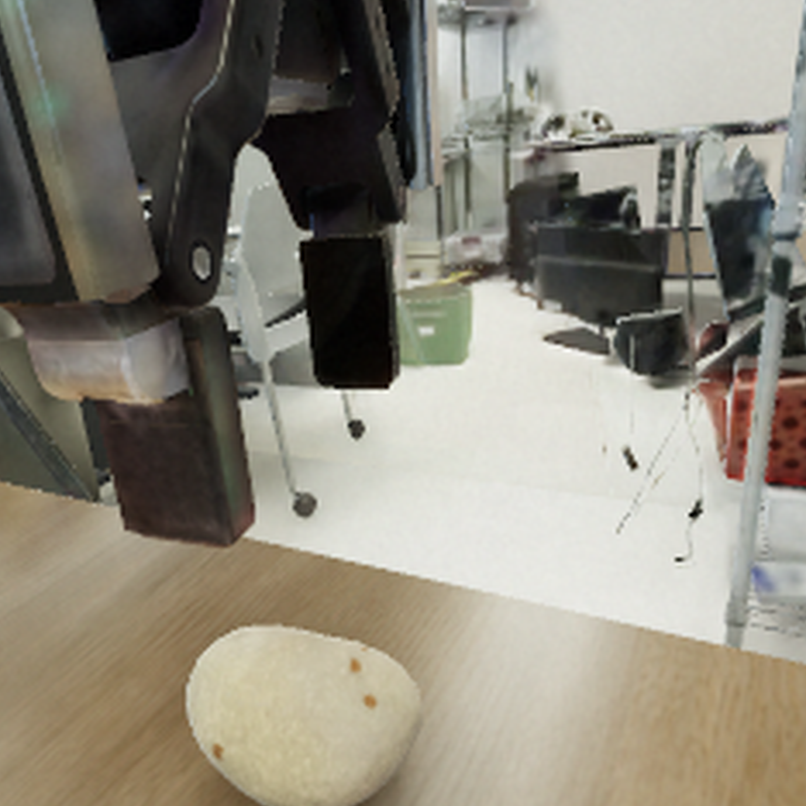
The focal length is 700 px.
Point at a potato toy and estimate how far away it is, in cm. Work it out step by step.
Location: (346, 731)
Endpoints: (196, 665), (399, 767)
Size in the image = √((399 − 196)² + (767 − 665)²) = 227 px
Real size ≈ 5.0 cm
Distance from the camera = focal length × real size ÷ size in the image = 700 × 5.0 ÷ 227 = 15.4 cm
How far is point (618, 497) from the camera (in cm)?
172.0
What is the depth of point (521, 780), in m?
0.164
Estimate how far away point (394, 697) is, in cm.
15.6
